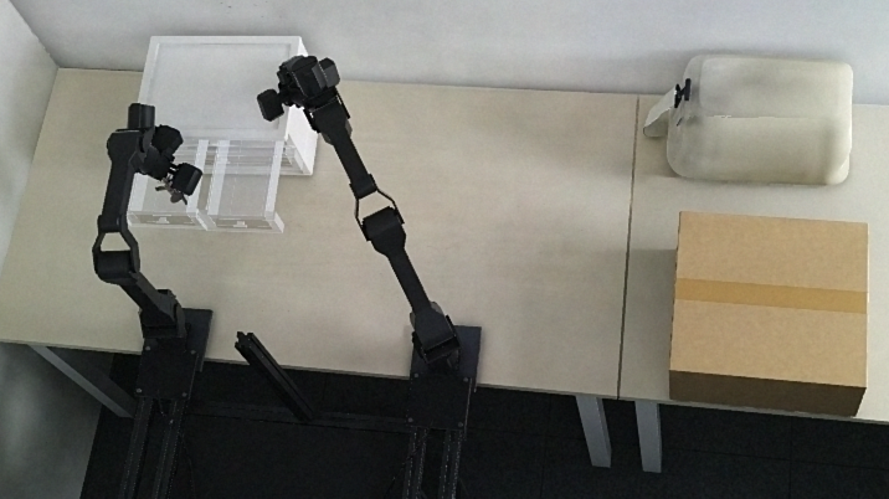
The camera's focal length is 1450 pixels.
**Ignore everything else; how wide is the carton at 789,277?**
0.36 metres

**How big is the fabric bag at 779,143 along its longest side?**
0.42 metres

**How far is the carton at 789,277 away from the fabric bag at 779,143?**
0.29 metres

